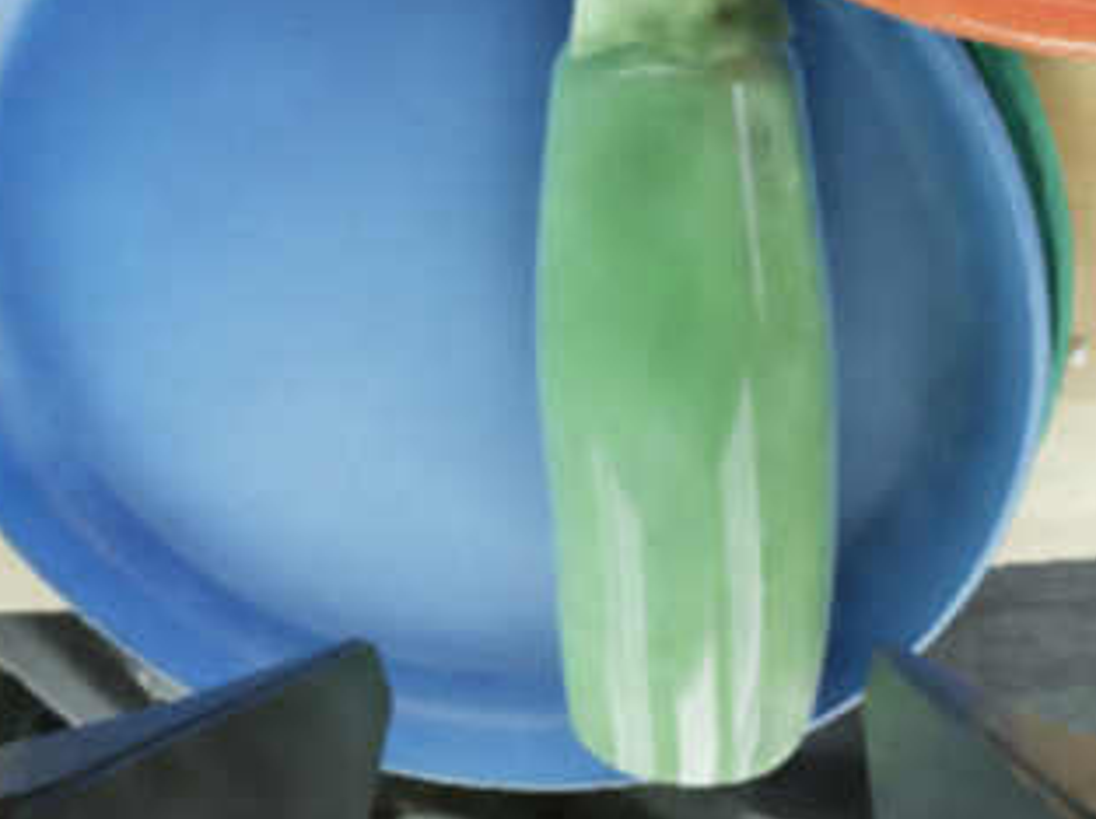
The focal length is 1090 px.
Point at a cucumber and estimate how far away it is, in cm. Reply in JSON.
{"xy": [719, 145], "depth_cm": 11.0}
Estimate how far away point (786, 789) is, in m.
1.689
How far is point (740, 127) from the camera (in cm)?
11.0
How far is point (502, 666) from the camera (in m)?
0.214
